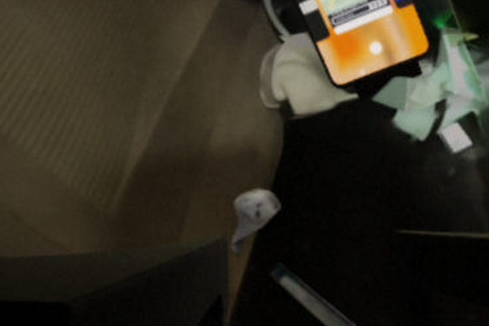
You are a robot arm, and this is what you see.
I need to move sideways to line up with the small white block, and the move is 10.3cm to the right.
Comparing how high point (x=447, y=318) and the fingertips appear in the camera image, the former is lower.
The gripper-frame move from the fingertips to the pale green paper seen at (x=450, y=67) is 11.5cm to the right, 5.1cm up and 14.4cm forward.
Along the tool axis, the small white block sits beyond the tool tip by 11.3cm.
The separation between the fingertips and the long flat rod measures 10.1cm.
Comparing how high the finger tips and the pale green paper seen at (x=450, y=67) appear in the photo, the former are lower.
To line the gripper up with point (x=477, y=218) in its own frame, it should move 9.8cm to the right and 2.4cm down.
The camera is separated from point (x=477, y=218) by 15.4cm.
